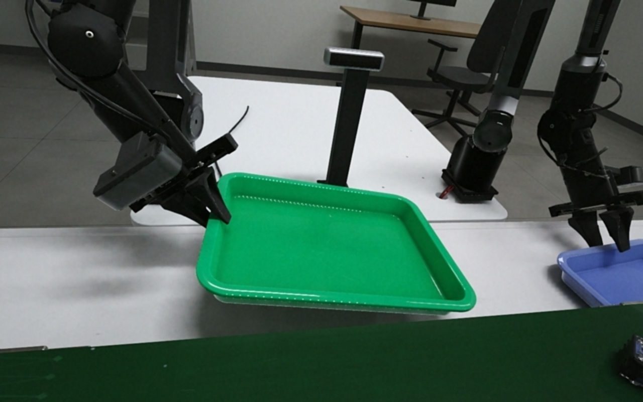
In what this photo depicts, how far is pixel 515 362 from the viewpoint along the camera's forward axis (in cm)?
33.2

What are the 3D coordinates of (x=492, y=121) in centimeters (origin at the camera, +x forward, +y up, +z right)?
(58.7, 13.6, 29.1)

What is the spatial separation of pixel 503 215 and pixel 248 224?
1.630ft

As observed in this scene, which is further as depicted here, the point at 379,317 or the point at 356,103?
the point at 356,103

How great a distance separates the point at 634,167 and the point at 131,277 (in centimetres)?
77.8

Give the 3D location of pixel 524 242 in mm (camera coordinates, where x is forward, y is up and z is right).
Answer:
(600, -73, 353)

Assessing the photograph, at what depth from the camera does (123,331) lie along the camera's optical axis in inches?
14.73

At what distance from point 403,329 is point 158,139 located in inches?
12.22

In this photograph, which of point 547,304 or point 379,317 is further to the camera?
point 547,304

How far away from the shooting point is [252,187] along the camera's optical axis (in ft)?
1.714

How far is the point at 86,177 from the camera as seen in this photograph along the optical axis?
1.797 m

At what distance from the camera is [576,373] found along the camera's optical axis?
331mm

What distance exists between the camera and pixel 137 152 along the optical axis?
31.2cm

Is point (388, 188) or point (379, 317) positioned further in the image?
point (388, 188)

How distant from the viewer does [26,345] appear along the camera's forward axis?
0.349 m

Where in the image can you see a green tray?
[361,248]

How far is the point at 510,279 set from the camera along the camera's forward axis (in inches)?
20.54

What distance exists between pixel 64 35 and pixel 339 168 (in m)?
0.415
